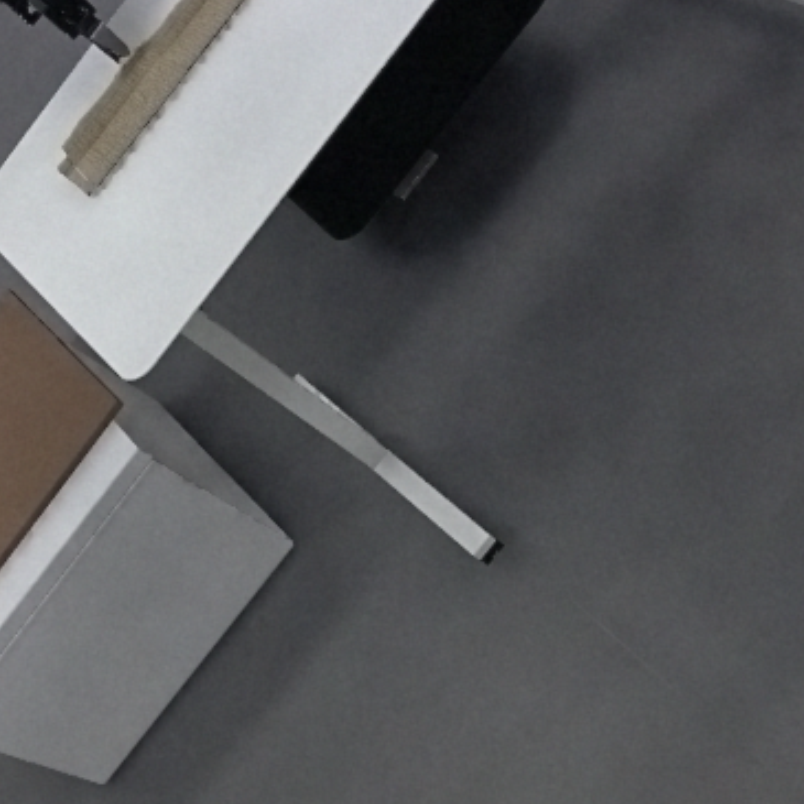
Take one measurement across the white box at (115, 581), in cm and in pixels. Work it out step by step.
Physical size ≈ 66.6 cm
Edges: (35, 762), (184, 430)
Apparent size = √((184 - 35)² + (762 - 430)²) = 364 px
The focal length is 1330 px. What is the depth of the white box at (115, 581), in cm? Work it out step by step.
Depth = focal length × physical size / apparent size = 1330 × 66.6 / 364 = 243.3 cm
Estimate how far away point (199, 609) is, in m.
2.377
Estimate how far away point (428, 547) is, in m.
2.255
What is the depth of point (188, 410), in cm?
276.1
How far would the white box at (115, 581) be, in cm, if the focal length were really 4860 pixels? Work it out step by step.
Depth = focal length × physical size / apparent size = 4860 × 66.6 / 364 = 889.2 cm
